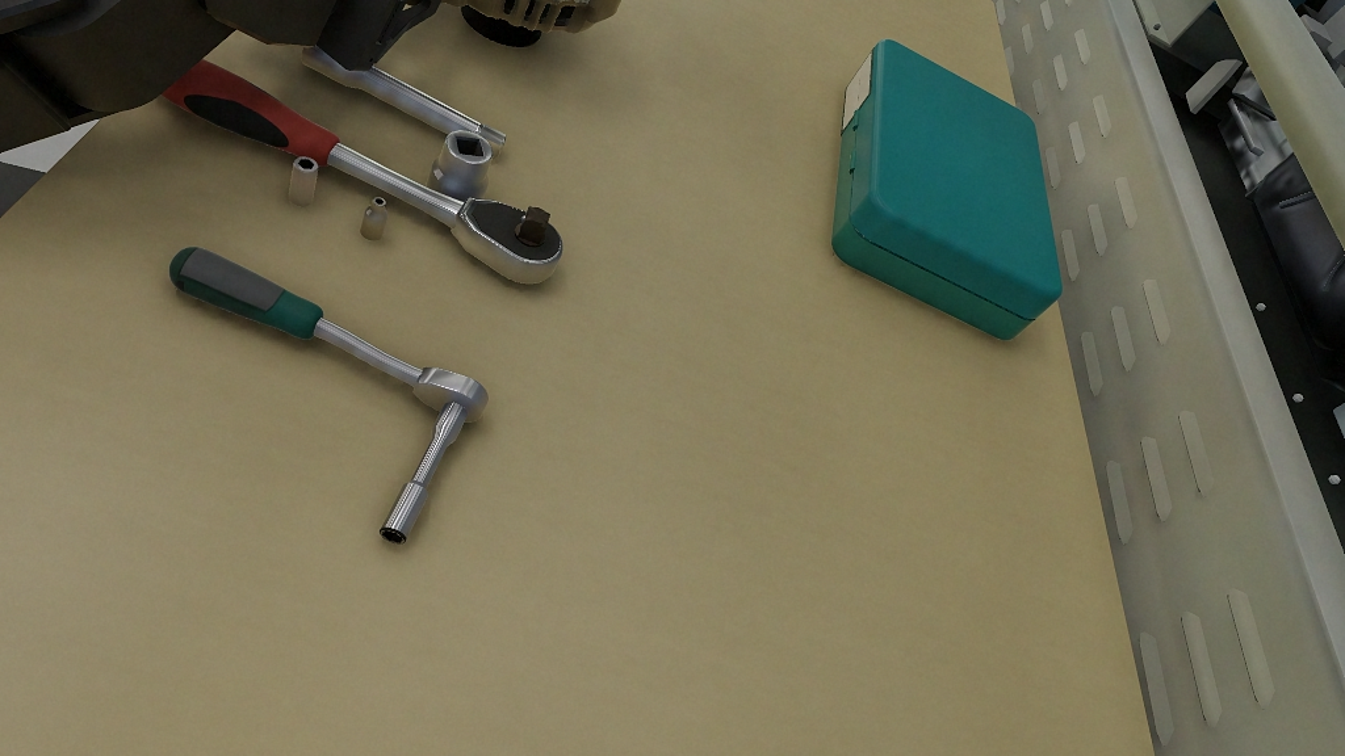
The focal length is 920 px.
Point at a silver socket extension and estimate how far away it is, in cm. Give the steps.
Location: (440, 431)
Opposite edges: (389, 541), (458, 404)
Apparent span = √((458 − 389)² + (541 − 404)²) = 153 px
Real span ≈ 7.0 cm
Distance from the camera = focal length × real span / apparent span = 920 × 7.0 / 153 = 42.1 cm
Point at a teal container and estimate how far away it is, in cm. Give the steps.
Location: (959, 219)
Opposite edges: (840, 137), (1055, 245)
Apparent span = √((1055 − 840)² + (245 − 137)²) = 241 px
Real span ≈ 18.4 cm
Distance from the camera = focal length × real span / apparent span = 920 × 18.4 / 241 = 70.2 cm
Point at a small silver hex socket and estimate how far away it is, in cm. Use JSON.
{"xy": [308, 172], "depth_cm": 46.8}
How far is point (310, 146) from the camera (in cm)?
48.9
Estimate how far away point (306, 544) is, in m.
0.38
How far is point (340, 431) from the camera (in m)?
0.42
